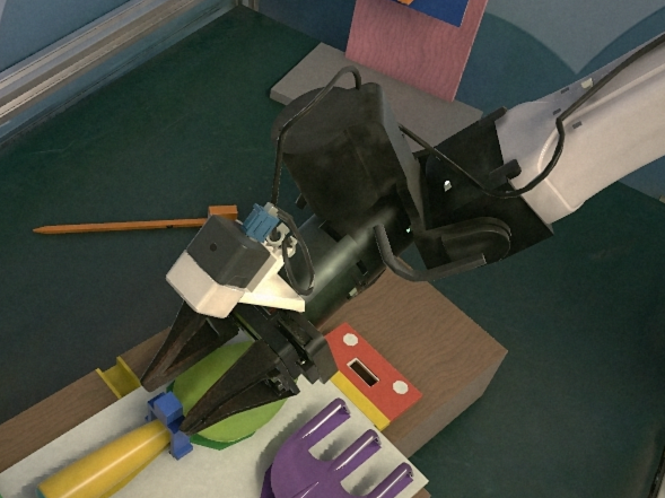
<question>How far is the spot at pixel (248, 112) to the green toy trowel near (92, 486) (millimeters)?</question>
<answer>542 mm</answer>
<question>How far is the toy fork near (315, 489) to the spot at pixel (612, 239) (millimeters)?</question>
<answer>515 mm</answer>
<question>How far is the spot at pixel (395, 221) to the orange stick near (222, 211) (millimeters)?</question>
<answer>299 mm</answer>
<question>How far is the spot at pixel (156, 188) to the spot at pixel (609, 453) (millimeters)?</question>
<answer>504 mm</answer>
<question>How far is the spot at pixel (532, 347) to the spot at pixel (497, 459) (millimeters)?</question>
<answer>132 mm</answer>
